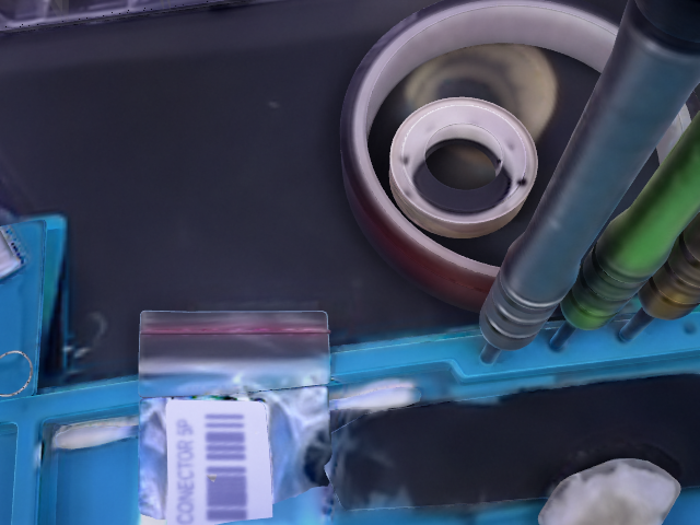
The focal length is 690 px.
How far is the small zip bag located at [261, 448] located from the slim green screwdriver located at [629, 232]? (in millimeters)
=> It comes to 89 millimetres.
Depth to point [269, 61], please. (in millimeters)
=> The camera is 202 millimetres from point [269, 61].
The tape rolls located at [389, 65] from the small tape roll located at [522, 164], distance? (in millimeters)
=> The distance is about 44 millimetres.
Could you work out the distance between point [490, 39] and point [202, 207]? (in millimeters)
=> It comes to 96 millimetres.
